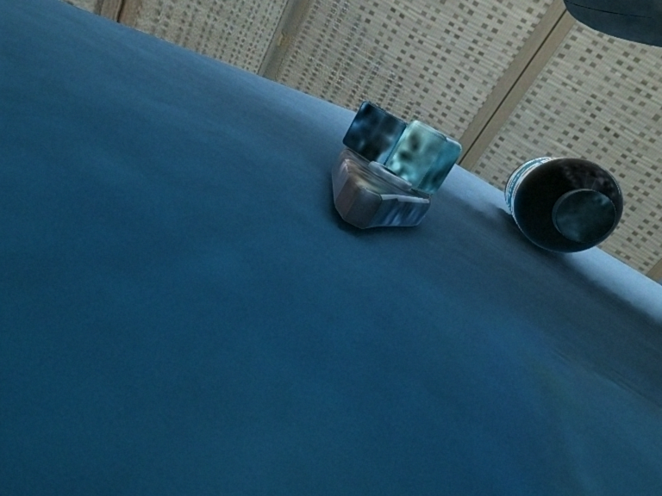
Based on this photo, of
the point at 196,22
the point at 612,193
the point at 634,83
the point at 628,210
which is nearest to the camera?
the point at 612,193

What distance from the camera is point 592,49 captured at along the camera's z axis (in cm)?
82.5

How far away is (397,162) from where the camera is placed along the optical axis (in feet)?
0.48

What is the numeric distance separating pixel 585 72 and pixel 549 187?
746 millimetres

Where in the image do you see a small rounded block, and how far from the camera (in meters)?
(378, 142), 0.151 meters

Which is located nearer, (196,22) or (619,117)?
(196,22)

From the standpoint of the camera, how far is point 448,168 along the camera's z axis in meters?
0.15

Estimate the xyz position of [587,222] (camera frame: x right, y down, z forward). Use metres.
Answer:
(0.146, -0.014, 0.239)

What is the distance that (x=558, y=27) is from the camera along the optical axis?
0.82m

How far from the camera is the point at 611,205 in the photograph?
0.765 feet

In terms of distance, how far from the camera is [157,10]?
0.58 m

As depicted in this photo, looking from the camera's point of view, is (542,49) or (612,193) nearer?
(612,193)

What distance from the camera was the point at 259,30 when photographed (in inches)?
34.19

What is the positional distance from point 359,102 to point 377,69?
78mm

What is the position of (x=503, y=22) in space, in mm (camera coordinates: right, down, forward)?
(350, -457, 850)

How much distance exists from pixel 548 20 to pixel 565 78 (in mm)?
118

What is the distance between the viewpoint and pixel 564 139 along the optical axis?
34.54 inches

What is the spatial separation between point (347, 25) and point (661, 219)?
787mm
